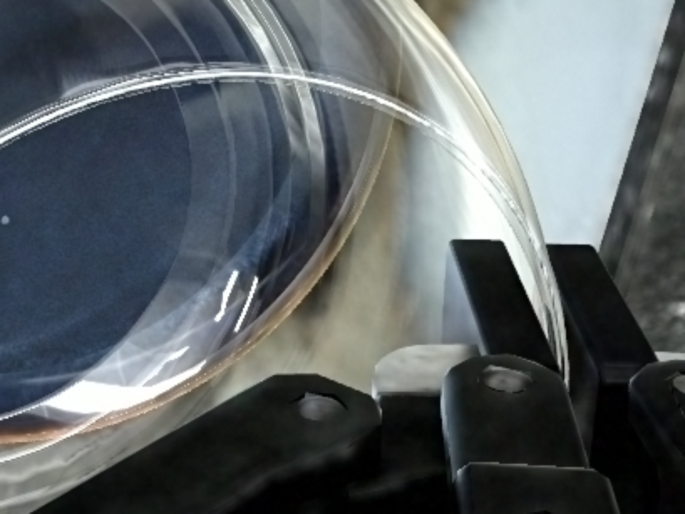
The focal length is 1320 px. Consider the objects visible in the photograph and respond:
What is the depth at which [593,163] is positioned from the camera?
1.138ft

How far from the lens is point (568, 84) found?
35.6 centimetres

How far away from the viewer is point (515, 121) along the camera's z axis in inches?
14.68

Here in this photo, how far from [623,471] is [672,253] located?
216 mm

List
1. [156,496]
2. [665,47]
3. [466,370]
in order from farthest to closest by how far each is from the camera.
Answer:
[665,47], [466,370], [156,496]

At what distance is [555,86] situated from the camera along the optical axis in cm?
36.0

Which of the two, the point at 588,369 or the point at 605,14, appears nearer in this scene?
the point at 588,369

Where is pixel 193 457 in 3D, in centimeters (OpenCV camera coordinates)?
(-1.3, 1.7, 11.3)

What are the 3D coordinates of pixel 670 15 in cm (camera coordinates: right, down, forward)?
(7.9, -5.9, 32.5)

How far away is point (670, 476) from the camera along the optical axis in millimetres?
120

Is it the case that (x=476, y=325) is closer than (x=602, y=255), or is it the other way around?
(x=476, y=325)

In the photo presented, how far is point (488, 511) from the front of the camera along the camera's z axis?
100mm

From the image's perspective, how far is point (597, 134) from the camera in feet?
1.136

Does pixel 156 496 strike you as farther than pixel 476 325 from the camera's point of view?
No

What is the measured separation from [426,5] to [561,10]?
62 mm

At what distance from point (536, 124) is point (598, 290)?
0.701 ft

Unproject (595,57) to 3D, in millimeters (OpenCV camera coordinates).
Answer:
(66, -52, 348)

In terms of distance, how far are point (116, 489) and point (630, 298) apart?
248 mm

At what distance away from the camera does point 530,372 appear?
13.0cm

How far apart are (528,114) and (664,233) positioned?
0.178 ft

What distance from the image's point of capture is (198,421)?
0.391 feet

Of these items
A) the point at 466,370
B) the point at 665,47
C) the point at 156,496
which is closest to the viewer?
the point at 156,496
